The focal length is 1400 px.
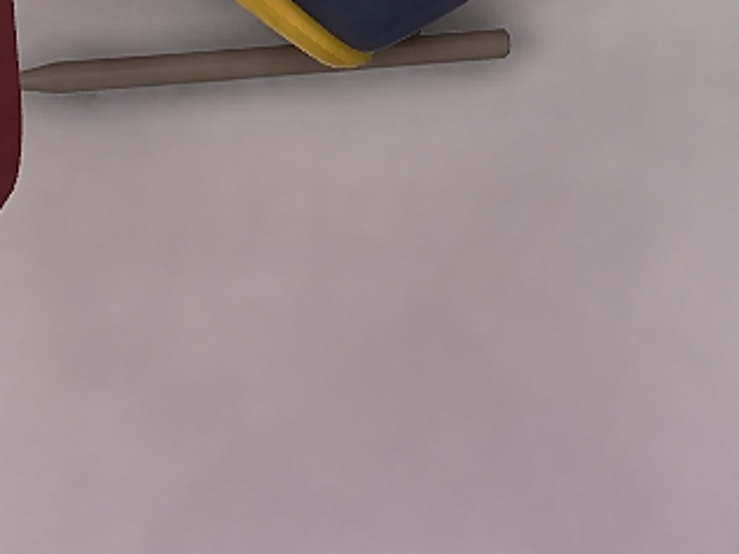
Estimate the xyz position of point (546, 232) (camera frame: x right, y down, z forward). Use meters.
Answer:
(0.045, -0.011, 0.359)

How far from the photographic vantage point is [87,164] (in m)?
0.332

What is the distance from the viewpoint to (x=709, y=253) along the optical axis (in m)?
0.369

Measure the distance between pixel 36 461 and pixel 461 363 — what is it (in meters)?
0.106

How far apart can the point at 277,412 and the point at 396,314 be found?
38 mm

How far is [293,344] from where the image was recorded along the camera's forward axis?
345 mm

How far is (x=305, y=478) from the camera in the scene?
346 millimetres

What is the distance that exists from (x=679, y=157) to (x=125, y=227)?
144 mm

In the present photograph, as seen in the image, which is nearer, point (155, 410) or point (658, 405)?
point (155, 410)

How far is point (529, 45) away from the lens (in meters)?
0.356

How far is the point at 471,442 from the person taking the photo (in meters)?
0.356

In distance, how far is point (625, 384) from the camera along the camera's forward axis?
365mm

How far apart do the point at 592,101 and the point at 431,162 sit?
46mm

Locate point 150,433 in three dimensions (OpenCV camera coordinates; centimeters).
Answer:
(-5.2, 3.8, 33.7)

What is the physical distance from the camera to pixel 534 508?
0.360m
